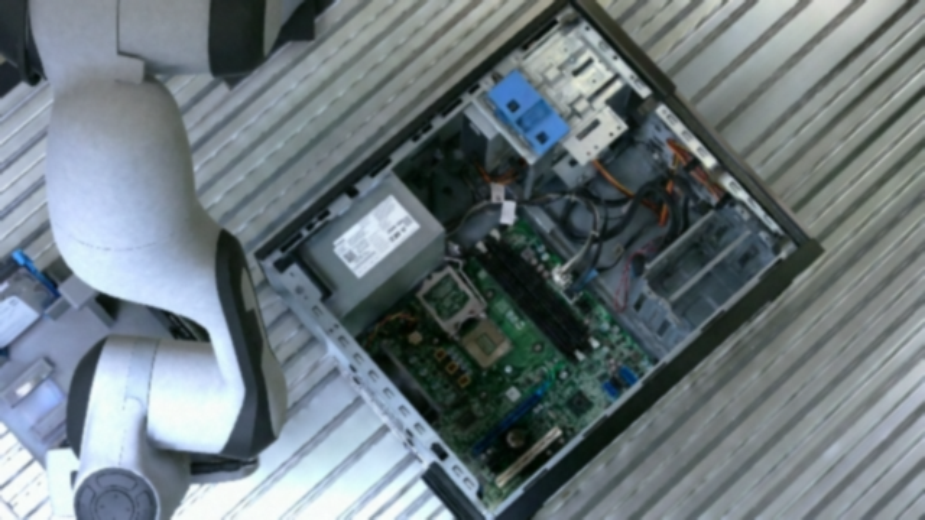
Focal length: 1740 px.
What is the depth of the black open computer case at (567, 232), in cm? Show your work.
Physical span ≈ 42.8 cm
Edge pixels: (370, 405), (701, 115)
Span in the image = √((701 - 370)² + (405 - 115)²) = 440 px
Distance = focal length × physical span / span in the image = 1740 × 42.8 / 440 = 169.3 cm
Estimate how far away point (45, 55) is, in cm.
123.5
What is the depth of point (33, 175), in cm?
185.0
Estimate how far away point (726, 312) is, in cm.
165.6
